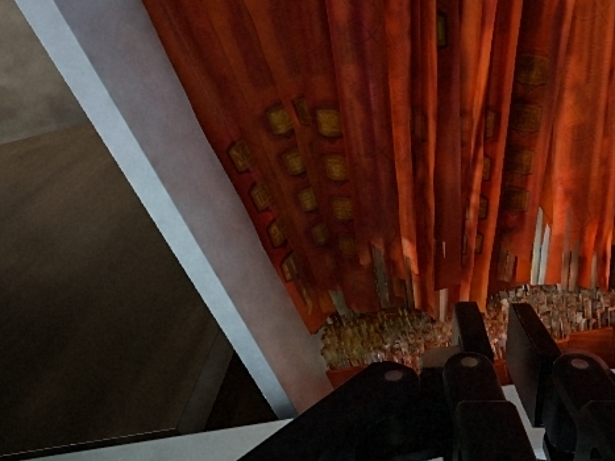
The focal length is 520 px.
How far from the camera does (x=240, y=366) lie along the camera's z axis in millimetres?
364

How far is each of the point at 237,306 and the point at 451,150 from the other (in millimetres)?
137

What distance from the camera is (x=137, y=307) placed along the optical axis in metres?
0.43

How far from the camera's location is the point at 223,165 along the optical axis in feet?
0.96

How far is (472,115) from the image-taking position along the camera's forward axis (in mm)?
251

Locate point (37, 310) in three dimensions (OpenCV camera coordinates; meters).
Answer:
(-0.213, 0.067, 0.484)

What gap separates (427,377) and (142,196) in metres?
0.17

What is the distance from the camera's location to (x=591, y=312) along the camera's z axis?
0.30 meters

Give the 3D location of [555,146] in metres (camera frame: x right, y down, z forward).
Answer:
(0.135, -0.046, 0.262)

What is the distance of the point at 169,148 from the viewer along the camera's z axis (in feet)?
0.83

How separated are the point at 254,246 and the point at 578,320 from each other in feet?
0.67

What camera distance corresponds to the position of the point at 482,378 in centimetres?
11.0

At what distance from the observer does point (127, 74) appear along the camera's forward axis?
235 millimetres

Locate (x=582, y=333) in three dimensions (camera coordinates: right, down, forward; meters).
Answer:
(0.173, 0.065, 0.294)

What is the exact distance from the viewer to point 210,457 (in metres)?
0.28
